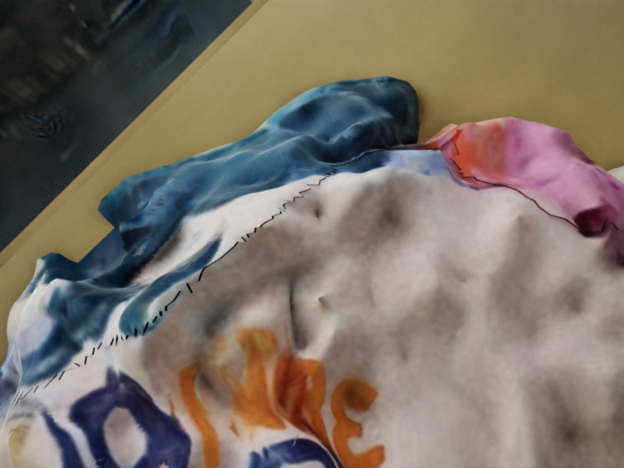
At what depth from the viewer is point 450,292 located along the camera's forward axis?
0.901ft

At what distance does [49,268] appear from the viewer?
0.38m

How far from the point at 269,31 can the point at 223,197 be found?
0.552 feet

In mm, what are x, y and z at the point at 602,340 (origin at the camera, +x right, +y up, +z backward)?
(125, -46, -273)

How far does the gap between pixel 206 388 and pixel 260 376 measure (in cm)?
2.5

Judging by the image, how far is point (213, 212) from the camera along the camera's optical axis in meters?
0.30

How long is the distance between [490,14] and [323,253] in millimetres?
239

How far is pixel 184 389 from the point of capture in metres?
0.25

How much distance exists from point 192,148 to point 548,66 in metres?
0.23

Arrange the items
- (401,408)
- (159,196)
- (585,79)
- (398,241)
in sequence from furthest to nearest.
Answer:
(585,79), (159,196), (398,241), (401,408)

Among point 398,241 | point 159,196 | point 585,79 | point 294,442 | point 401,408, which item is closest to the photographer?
point 294,442

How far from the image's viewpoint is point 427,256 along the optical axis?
0.919ft

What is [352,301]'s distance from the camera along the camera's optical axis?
0.26 m

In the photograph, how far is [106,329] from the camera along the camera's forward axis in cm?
27.8

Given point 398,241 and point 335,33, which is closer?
point 398,241

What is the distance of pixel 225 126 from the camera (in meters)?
0.41

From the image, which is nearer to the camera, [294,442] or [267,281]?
[294,442]

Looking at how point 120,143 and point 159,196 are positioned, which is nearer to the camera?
point 159,196

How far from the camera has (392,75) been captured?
41.1 centimetres

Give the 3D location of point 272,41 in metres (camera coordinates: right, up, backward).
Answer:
(-0.027, 0.130, -0.426)

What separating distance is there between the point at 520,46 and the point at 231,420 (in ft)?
1.00

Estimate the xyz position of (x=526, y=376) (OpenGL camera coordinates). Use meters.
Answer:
(0.090, -0.060, -0.266)

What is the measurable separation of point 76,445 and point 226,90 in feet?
0.83
